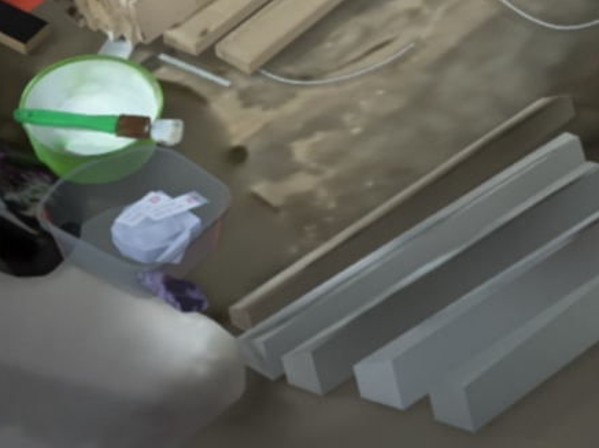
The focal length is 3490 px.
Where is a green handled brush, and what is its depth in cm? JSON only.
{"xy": [140, 128], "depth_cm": 343.1}
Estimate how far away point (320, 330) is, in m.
3.307
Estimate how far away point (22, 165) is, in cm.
343.8
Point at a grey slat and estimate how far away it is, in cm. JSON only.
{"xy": [458, 393], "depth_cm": 321.2}
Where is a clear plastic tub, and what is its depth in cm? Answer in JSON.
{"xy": [125, 180], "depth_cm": 344.7}
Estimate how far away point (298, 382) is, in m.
3.281
